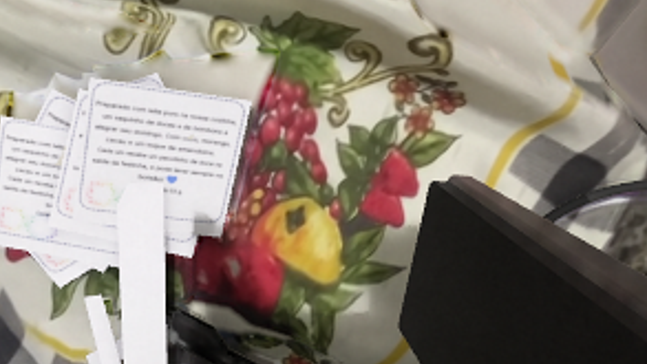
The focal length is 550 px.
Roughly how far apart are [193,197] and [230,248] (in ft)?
0.09

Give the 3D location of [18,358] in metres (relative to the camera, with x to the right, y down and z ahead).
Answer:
(-0.134, 0.077, 0.215)

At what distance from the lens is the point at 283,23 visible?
0.732ft

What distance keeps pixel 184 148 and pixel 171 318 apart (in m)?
0.08

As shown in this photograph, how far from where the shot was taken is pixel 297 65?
23.5cm

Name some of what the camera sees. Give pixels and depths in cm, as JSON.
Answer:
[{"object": "white card offcut", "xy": [107, 349], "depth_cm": 22.7}]

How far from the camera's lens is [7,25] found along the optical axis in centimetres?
18.8

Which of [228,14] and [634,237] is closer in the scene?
[228,14]

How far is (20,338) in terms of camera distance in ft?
0.70

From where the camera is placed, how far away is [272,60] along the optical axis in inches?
9.17

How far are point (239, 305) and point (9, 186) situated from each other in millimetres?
110

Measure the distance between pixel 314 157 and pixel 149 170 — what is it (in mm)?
69

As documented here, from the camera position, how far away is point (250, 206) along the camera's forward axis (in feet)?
0.77

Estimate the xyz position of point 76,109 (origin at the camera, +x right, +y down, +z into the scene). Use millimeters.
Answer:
(-98, -29, 205)

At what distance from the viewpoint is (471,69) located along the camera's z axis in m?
0.23

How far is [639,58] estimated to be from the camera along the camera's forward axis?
0.26 m
